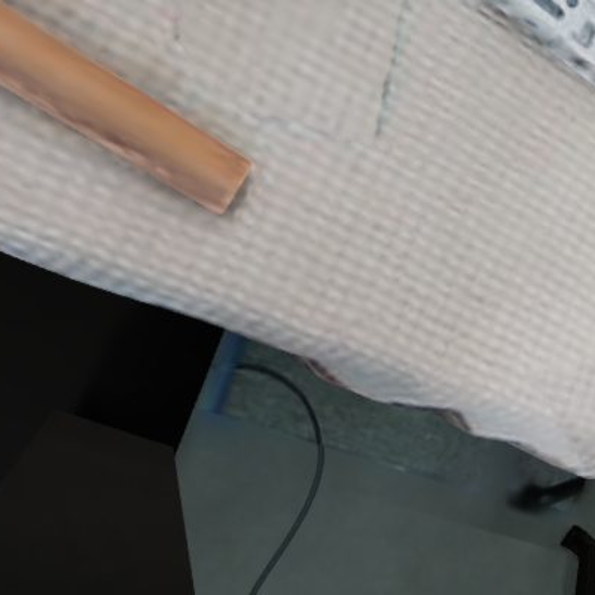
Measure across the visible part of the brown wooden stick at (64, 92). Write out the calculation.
Physical span ≈ 3.0 cm
Edge pixels: (51, 114), (86, 56)
Apparent span = √((86 - 51)² + (114 - 56)²) = 68 px
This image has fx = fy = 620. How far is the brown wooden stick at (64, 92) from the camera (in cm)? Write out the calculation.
Distance = focal length · physical span / apparent span = 620 · 3.0 / 68 = 27.4 cm
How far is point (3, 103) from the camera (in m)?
0.286
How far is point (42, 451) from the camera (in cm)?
54.8
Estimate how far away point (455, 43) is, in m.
0.361
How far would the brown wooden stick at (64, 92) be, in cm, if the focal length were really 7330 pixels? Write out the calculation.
Distance = focal length · physical span / apparent span = 7330 · 3.0 / 68 = 323.4 cm
